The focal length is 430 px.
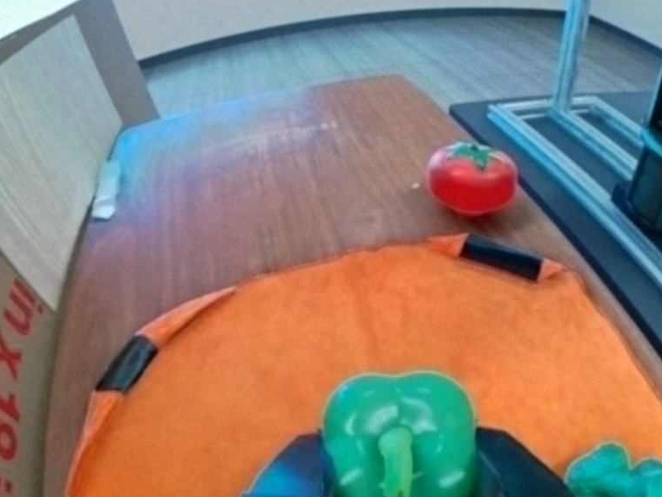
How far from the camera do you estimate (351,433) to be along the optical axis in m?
0.101

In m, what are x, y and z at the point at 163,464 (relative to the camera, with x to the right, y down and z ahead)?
(-0.082, 0.100, 0.174)

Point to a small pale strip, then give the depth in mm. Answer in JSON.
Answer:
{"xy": [111, 171], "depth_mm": 379}

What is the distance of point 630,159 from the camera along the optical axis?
1.307 ft

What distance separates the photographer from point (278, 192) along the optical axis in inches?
12.60

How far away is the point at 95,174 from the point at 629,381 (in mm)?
453

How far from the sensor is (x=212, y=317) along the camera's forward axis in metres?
0.234

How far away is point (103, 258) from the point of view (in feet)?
0.954

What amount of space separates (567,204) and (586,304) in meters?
0.208

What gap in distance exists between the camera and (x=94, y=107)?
39.7 cm

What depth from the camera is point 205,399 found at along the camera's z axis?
0.198m

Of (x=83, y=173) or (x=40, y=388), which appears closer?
(x=40, y=388)

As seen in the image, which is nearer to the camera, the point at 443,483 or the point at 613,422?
the point at 443,483

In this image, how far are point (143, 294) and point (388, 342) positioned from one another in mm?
160

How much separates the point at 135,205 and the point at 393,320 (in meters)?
0.241

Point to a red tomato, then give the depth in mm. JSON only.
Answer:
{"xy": [478, 189], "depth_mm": 241}

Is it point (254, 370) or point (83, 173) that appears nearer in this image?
point (254, 370)

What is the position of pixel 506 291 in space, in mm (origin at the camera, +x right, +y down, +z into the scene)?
(99, 24, 225)

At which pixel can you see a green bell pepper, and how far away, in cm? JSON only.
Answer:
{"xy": [371, 431], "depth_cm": 10.1}

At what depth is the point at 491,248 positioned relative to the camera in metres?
0.238
